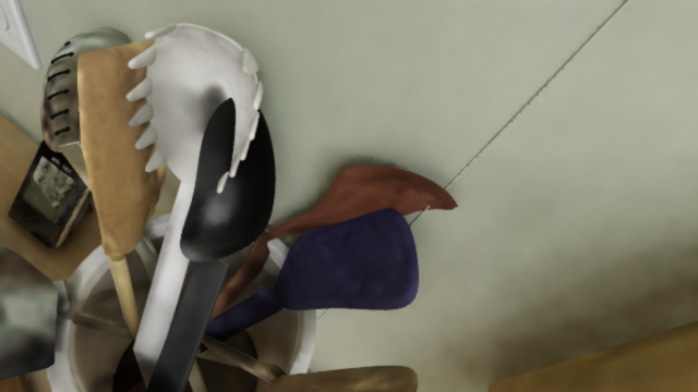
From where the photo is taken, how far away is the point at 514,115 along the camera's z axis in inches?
5.25

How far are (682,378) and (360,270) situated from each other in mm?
132

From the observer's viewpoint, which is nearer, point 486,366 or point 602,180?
point 602,180

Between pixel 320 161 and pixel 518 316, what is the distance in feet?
0.425

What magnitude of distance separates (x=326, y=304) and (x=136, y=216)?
0.114 m

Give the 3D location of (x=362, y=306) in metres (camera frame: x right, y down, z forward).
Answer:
(0.007, 0.056, 0.189)

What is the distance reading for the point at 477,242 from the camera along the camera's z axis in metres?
0.177

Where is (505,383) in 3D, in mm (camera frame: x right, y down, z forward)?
(93, 112, 223)

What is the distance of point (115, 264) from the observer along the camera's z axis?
196mm

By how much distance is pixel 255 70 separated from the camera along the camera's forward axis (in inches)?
6.21

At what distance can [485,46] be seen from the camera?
0.126 metres

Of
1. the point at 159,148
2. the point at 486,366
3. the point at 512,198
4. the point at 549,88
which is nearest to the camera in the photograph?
the point at 549,88

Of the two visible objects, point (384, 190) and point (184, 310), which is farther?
point (184, 310)

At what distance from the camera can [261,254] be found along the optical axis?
0.257m

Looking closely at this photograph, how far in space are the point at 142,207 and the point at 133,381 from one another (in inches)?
7.76

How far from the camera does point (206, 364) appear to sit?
0.354m

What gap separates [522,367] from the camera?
211 mm
